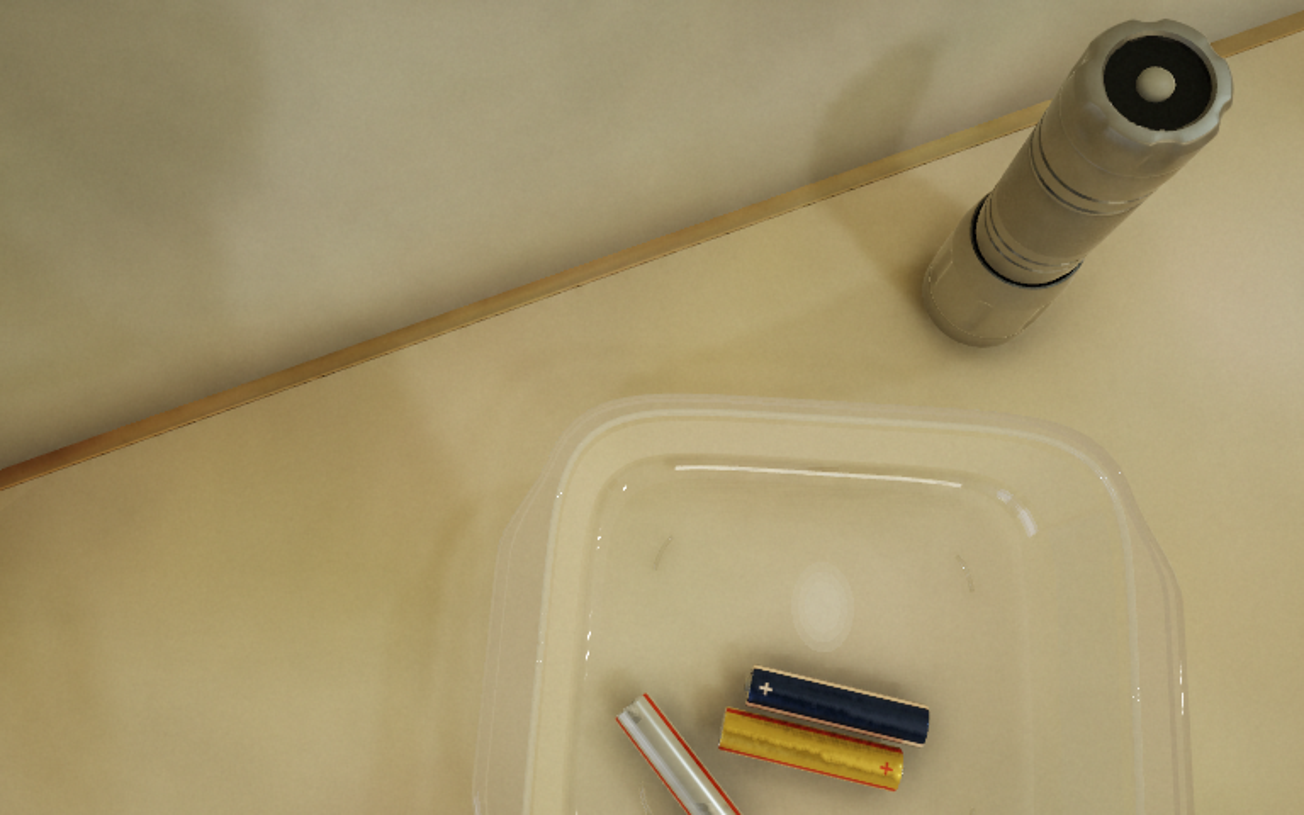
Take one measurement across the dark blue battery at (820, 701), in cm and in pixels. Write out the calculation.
True size ≈ 4.4 cm
Edge pixels: (745, 684), (928, 727)
Apparent size = √((928 − 745)² + (727 − 684)²) = 188 px
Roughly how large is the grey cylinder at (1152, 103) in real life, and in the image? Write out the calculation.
True size ≈ 2.6 cm
Edge pixels: (1091, 42), (1200, 151)
Apparent size = √((1200 − 1091)² + (151 − 42)²) = 154 px
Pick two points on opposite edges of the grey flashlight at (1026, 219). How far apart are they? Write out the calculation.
True size ≈ 2.6 cm
Edge pixels: (988, 191), (1083, 262)
Apparent size = √((1083 − 988)² + (262 − 191)²) = 119 px
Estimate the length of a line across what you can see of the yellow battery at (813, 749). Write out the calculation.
True size ≈ 4.4 cm
Edge pixels: (719, 727), (902, 771)
Apparent size = √((902 − 719)² + (771 − 727)²) = 188 px
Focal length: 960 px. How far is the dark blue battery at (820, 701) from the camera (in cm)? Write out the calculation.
Distance from the camera = focal length × true size ÷ apparent size = 960 × 4.4 ÷ 188 = 22.5 cm
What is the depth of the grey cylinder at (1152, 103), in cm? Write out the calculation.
Distance from the camera = focal length × true size ÷ apparent size = 960 × 2.6 ÷ 154 = 16.2 cm
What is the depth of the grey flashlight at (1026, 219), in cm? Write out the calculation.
Distance from the camera = focal length × true size ÷ apparent size = 960 × 2.6 ÷ 119 = 21.0 cm
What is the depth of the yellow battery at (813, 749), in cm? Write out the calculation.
Distance from the camera = focal length × true size ÷ apparent size = 960 × 4.4 ÷ 188 = 22.5 cm
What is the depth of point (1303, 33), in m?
0.282
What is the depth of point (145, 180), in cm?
17.1
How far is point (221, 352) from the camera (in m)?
0.246
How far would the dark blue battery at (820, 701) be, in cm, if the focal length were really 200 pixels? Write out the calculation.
Distance from the camera = focal length × true size ÷ apparent size = 200 × 4.4 ÷ 188 = 4.7 cm
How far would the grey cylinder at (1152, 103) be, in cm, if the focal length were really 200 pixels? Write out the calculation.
Distance from the camera = focal length × true size ÷ apparent size = 200 × 2.6 ÷ 154 = 3.4 cm
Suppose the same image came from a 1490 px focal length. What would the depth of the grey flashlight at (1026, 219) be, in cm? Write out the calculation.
Distance from the camera = focal length × true size ÷ apparent size = 1490 × 2.6 ÷ 119 = 32.6 cm
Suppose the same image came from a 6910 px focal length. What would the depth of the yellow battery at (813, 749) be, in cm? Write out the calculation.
Distance from the camera = focal length × true size ÷ apparent size = 6910 × 4.4 ÷ 188 = 161.7 cm
